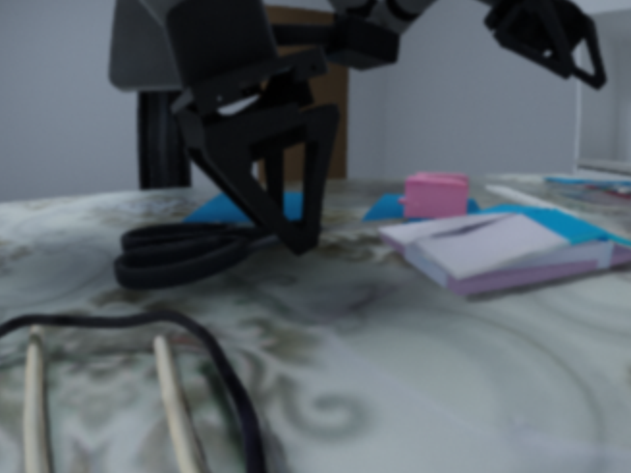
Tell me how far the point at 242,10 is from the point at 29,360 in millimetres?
170

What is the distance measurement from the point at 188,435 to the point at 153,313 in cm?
5.5

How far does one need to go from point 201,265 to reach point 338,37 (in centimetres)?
15.0

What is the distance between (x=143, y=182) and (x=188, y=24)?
0.518 m

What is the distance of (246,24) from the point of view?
0.151m

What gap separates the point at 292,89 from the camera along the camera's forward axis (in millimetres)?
175

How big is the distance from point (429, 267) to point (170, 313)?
0.123 m

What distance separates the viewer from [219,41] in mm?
149

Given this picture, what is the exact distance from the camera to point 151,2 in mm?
147

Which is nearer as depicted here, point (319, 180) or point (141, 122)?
point (319, 180)

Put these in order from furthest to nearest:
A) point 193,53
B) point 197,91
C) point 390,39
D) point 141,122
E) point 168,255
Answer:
point 141,122
point 390,39
point 168,255
point 193,53
point 197,91

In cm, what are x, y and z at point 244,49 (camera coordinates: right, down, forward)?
(-3.6, -8.8, 15.5)

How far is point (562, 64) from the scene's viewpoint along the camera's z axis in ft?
0.721

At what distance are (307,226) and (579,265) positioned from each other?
0.505 feet

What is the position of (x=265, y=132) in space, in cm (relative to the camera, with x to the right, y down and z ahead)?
(-2.2, -4.5, 15.2)

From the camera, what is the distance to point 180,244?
18.1cm

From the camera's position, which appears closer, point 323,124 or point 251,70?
point 251,70

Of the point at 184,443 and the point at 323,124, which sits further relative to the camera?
the point at 323,124

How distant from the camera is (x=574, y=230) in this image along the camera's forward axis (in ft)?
0.554

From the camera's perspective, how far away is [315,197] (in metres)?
0.189

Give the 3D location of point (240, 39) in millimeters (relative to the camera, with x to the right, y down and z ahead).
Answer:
(-38, -92, 152)

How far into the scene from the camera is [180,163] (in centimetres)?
61.5

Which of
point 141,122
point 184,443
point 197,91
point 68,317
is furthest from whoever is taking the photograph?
point 141,122
